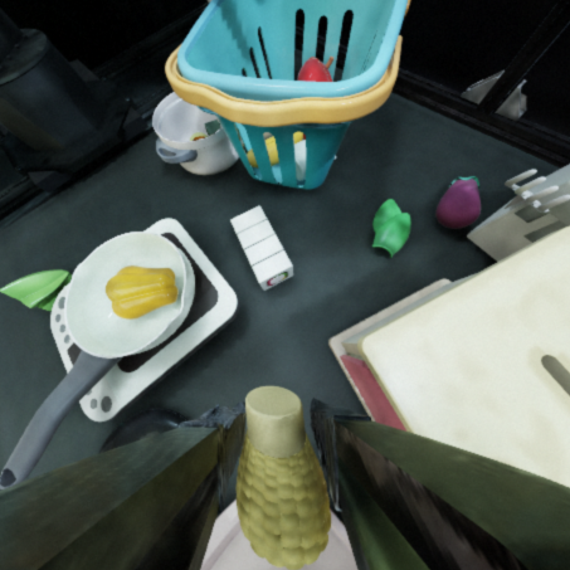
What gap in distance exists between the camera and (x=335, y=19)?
0.746ft

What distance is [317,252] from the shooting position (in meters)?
0.23

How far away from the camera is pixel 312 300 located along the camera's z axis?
0.22m

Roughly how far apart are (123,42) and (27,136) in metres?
0.30

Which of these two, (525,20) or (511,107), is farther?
(511,107)

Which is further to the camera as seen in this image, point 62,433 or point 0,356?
point 0,356

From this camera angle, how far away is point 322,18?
0.31 meters

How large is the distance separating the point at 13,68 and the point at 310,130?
0.37 m

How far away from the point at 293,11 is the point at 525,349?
422mm

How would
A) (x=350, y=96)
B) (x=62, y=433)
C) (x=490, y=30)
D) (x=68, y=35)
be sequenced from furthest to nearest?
(x=68, y=35) → (x=490, y=30) → (x=62, y=433) → (x=350, y=96)

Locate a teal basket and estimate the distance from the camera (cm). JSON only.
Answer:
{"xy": [254, 106], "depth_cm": 12.7}

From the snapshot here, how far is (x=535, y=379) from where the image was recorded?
9.2 cm

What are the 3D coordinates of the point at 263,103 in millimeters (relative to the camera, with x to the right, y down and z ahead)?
(-16, -131, 130)

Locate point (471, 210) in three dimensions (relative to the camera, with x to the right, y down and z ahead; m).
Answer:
(0.195, -0.080, 0.200)

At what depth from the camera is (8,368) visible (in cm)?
21.8

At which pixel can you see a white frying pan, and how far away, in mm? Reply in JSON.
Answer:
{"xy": [92, 363], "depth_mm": 153}

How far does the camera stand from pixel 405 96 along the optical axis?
0.30 metres

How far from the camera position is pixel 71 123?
0.26 m

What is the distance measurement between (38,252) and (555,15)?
2.169 feet
